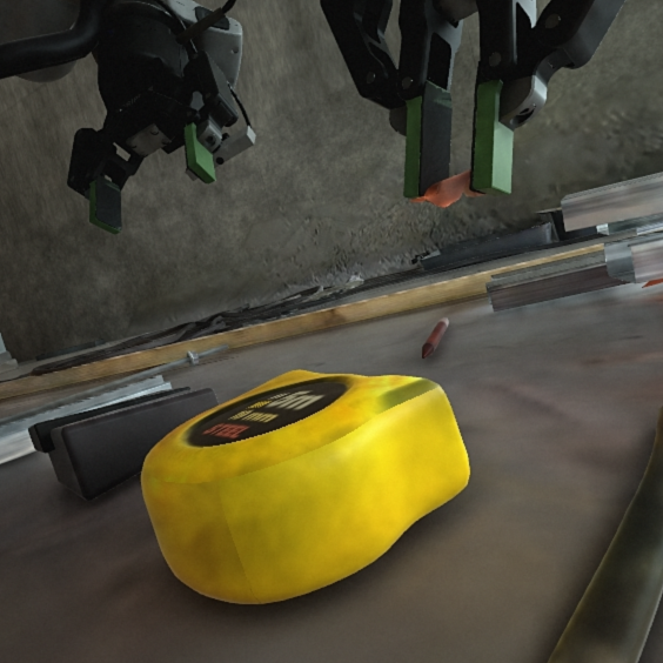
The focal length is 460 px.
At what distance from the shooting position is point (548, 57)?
16.3 centimetres

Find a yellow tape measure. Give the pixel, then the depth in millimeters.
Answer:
(394,456), 97 millimeters

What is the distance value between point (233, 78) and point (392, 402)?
0.450 meters

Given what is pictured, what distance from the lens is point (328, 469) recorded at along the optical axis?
0.286ft

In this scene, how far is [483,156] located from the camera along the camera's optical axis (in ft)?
0.570

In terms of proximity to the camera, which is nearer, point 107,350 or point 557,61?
point 557,61

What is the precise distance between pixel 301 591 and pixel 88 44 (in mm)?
443

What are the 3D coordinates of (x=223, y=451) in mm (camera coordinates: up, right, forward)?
(-24, -22, 91)

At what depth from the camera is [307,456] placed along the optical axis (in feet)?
0.285

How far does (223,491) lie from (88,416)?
14.2cm

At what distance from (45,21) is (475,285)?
1.536 feet

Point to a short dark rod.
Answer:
(594, 635)

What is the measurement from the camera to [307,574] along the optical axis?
8.8cm

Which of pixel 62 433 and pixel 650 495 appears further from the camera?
pixel 62 433

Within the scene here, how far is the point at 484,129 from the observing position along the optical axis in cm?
17.3

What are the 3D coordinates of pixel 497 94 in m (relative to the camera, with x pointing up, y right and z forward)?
(0.087, 0.061, 0.171)

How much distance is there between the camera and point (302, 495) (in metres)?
0.086

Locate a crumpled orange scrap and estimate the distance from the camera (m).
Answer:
[454, 189], 0.178 m

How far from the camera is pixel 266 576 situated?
0.087 m

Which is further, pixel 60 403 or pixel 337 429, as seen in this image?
pixel 60 403
